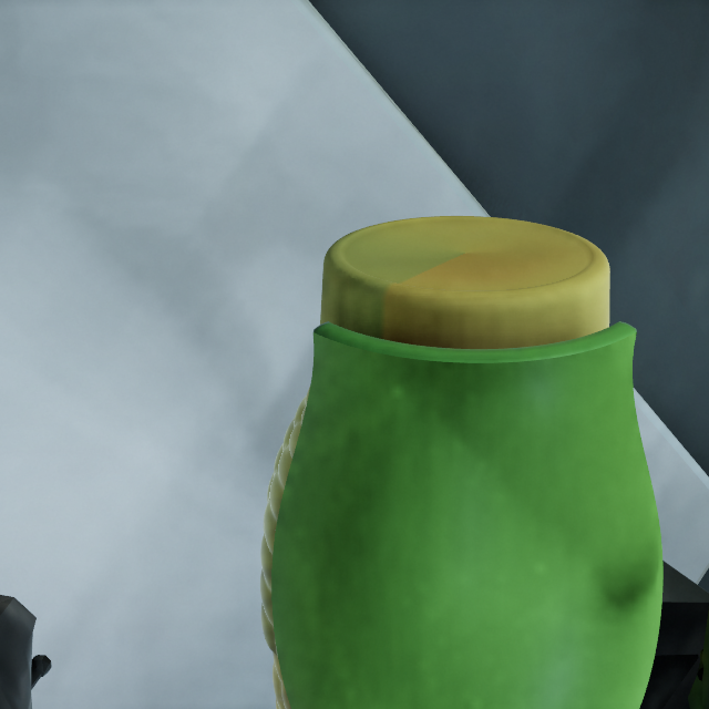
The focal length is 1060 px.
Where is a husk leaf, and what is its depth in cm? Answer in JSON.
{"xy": [532, 582], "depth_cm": 8.4}
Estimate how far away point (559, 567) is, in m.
0.085
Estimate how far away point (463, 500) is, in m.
0.083
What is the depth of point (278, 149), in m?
0.205
